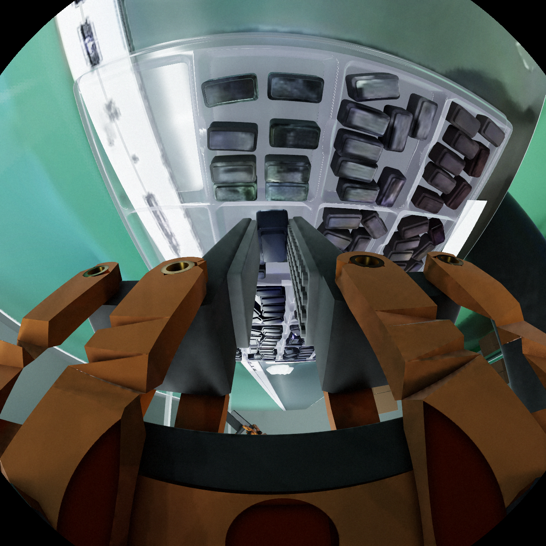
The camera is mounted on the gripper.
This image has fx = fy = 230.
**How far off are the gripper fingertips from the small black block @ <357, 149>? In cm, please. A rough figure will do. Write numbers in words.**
Seven centimetres

